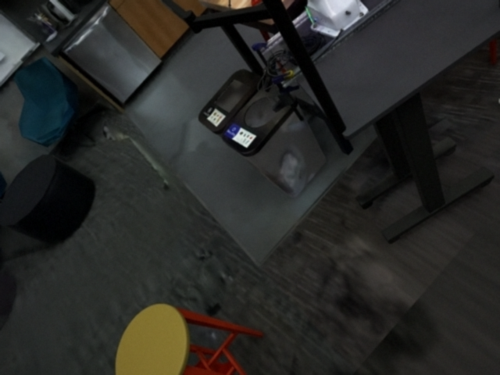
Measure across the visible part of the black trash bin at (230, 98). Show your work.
Real size ~ 39.8 cm
Edges: (206, 127), (253, 73)
Apparent size = sqrt((253 - 206)**2 + (127 - 73)**2) = 72 px
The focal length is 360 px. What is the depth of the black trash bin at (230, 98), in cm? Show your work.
Distance = focal length * real size / apparent size = 360 * 39.8 / 72 = 199.0 cm
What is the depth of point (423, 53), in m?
1.03
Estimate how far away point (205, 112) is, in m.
2.07
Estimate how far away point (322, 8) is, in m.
1.22
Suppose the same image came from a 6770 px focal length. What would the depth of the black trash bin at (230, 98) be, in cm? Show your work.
Distance = focal length * real size / apparent size = 6770 * 39.8 / 72 = 3742.3 cm
